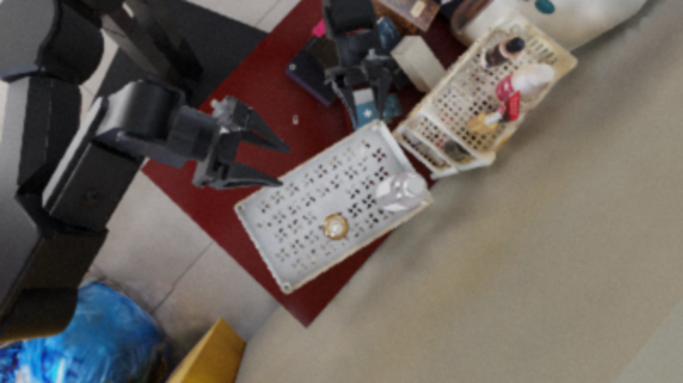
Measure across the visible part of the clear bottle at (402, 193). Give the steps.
True size ≈ 5.7 cm
Endpoints: (396, 175), (407, 207)
Apparent size = √((407 - 396)² + (207 - 175)²) = 34 px
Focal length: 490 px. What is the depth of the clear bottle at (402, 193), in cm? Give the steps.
Depth = focal length × true size / apparent size = 490 × 5.7 / 34 = 82.1 cm
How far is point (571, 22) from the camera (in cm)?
95.7
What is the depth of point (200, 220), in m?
1.27
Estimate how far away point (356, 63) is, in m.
0.76
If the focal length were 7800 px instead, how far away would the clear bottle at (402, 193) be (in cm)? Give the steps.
Depth = focal length × true size / apparent size = 7800 × 5.7 / 34 = 1307.6 cm
